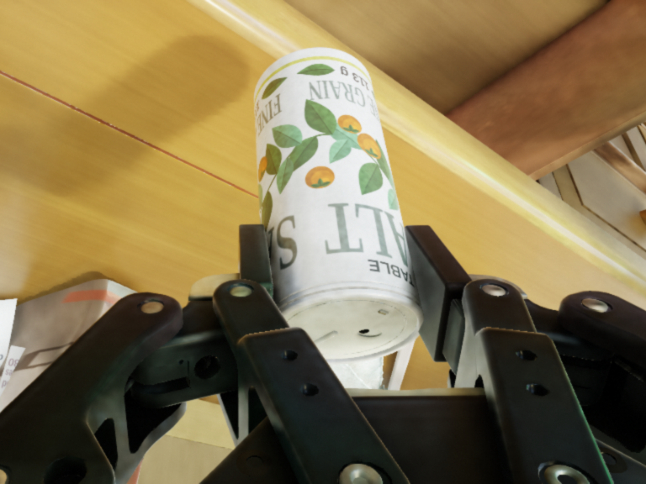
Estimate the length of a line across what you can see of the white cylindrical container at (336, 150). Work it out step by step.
Actual size ≈ 9.8 cm
Opposite edges: (291, 53), (360, 362)
Size in pixels = √((360 - 291)² + (362 - 53)²) = 317 px
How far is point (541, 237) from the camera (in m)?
0.36
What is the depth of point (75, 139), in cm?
29.5
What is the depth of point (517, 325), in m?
0.11
